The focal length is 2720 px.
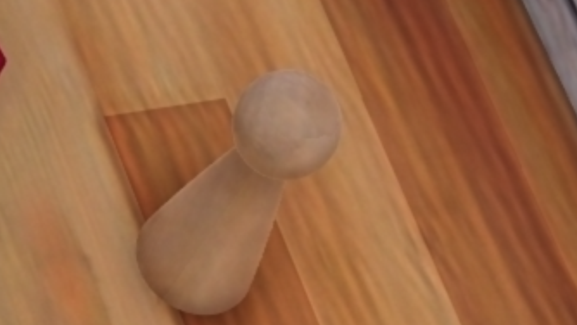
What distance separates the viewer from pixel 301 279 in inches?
21.25

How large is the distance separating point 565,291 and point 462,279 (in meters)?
0.024

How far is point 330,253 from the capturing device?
546mm

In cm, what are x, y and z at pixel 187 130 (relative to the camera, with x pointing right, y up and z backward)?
(-2.0, 0.6, -54.9)

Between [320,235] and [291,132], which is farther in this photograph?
[320,235]

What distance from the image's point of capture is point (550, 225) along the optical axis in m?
0.570

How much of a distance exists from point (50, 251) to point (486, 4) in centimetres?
12.6

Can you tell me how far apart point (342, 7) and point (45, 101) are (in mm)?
75

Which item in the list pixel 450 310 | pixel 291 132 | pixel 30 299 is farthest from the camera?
pixel 450 310

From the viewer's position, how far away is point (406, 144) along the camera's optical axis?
56.7 cm

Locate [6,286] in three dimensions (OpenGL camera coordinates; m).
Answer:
(-0.053, -0.023, -0.514)

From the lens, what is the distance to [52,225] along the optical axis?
0.525 metres

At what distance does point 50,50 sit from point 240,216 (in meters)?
0.065

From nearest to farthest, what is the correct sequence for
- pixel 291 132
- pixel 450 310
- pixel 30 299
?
pixel 291 132
pixel 30 299
pixel 450 310

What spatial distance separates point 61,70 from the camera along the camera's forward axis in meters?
0.545

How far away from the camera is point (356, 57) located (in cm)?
57.4

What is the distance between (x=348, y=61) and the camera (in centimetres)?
57.3

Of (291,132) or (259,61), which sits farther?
(259,61)

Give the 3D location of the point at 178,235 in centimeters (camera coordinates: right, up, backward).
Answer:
(-2.1, -1.4, -51.5)

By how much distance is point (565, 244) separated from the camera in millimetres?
569

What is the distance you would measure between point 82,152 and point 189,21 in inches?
1.70
